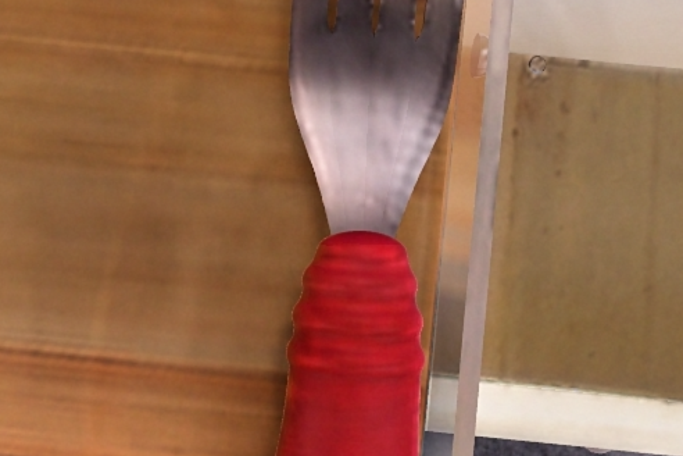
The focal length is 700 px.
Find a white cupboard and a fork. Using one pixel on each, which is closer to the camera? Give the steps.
White cupboard: pixel (529, 416), depth ≈ 18.2 cm
Fork: pixel (349, 394), depth ≈ 9.1 cm
Comparison: 9.1 < 18.2
Answer: fork
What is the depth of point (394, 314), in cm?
9.4
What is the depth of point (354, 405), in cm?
9.1
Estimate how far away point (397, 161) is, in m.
0.102
